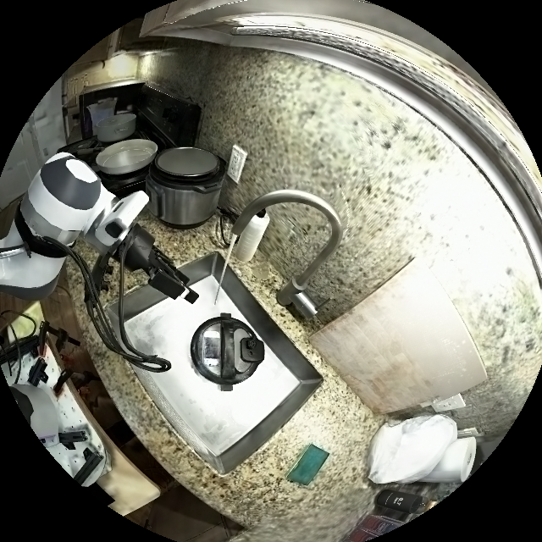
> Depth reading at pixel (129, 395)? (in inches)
12
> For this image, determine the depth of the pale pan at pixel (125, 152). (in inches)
25
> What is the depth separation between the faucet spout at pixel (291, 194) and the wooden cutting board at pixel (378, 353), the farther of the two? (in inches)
5
